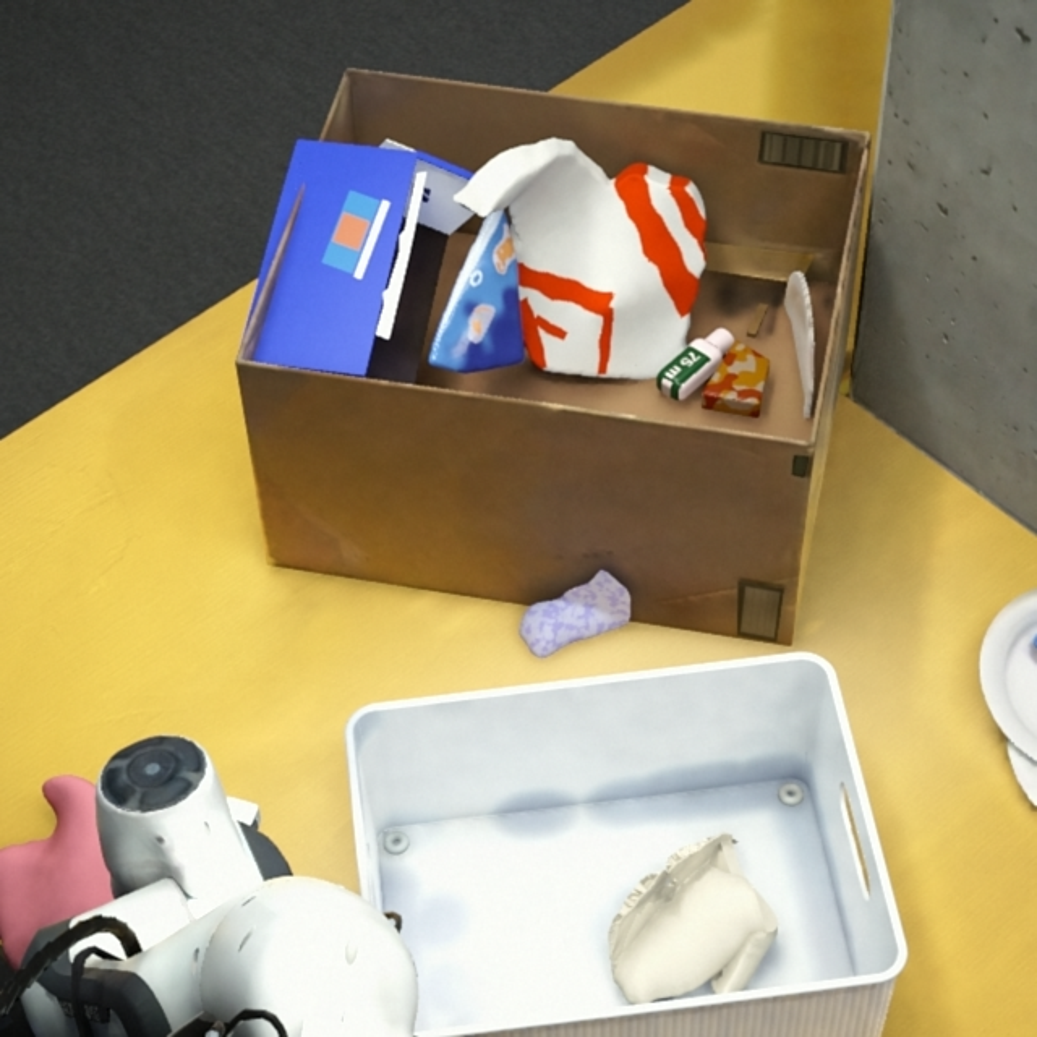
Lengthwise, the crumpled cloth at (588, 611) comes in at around 0.10 m.
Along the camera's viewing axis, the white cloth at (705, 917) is 1.96 m out.
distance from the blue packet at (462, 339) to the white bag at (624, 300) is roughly 0.16 m
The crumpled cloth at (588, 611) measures 0.04 m across.
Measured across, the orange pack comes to 0.05 m.
